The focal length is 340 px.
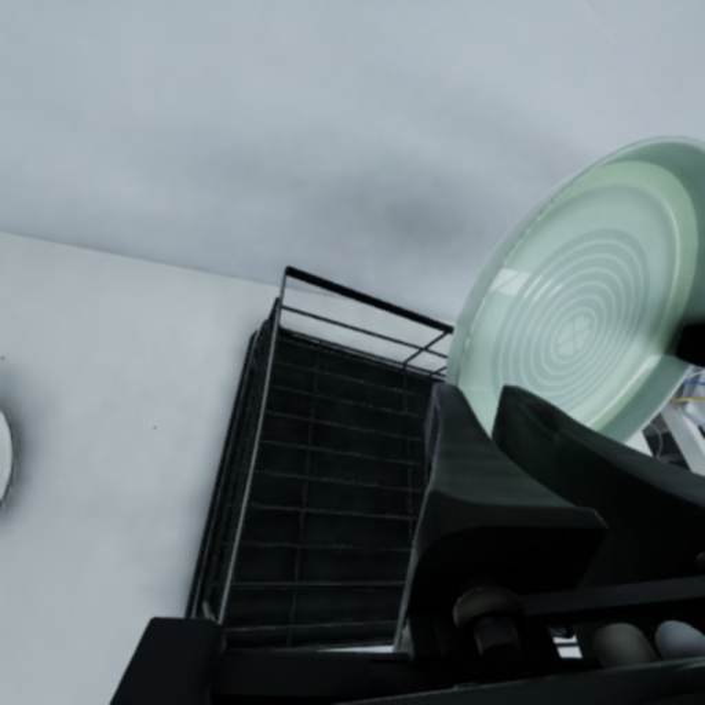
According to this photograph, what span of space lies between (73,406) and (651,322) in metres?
0.440

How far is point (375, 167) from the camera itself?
30.7 centimetres

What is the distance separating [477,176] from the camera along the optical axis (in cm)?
32.6

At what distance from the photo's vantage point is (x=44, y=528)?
0.852ft

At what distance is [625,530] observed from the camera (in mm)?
66

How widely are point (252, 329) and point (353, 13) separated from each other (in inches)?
11.51

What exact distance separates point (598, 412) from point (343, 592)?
0.269 metres

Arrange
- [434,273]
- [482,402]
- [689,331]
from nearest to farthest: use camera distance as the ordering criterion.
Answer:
[482,402]
[689,331]
[434,273]

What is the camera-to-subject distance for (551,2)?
0.215m

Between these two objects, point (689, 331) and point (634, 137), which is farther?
point (634, 137)

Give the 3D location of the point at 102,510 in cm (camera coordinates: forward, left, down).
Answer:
(27.9, 20.3, 12.8)

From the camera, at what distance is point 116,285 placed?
0.357 meters

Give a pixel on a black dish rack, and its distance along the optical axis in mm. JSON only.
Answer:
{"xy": [219, 541], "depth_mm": 277}

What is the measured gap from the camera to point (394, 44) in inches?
8.92

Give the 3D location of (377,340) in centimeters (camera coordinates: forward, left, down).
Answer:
(48.9, -3.6, -1.7)

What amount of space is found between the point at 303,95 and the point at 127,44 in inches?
4.34

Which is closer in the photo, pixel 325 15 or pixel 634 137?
pixel 325 15

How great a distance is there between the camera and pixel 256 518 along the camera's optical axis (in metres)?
0.315
